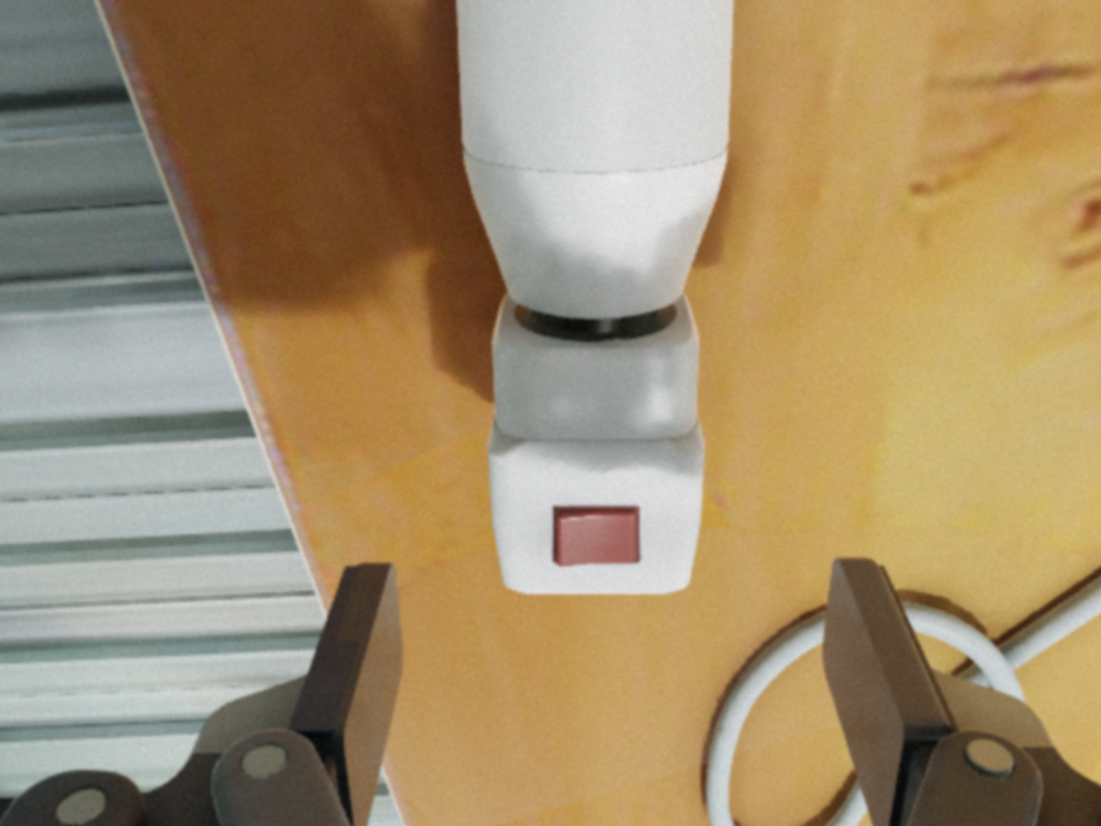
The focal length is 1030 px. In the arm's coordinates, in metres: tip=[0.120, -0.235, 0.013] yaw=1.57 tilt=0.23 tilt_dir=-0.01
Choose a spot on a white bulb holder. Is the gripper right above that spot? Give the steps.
White bulb holder: at (556, 512)
Going straight down, the gripper lands at: (609, 476)
Offset right in the picture ≈ -0.010 m
Offset up in the picture ≈ -0.007 m
Picture right, in the arm's axes = (cos(yaw), sin(yaw)) = (cos(1.57), sin(1.57)) = (0.001, 1.000)
Picture up, in the arm's axes = (-sin(yaw), cos(yaw)) = (-1.000, 0.001)
Move = offset right × picture right + offset up × picture up = -0.010 × (0.001, 1.000) + (-0.007) × (-1.000, 0.001) = (0.007, -0.010) m
New position = tip + move = (0.120, -0.235) + (0.007, -0.010) = (0.127, -0.245) m
Length of the move = √(0.007² + (-0.010)²) = 0.012 m
Lined up (within 0.02 m)? 0.012 < 0.02, so yes
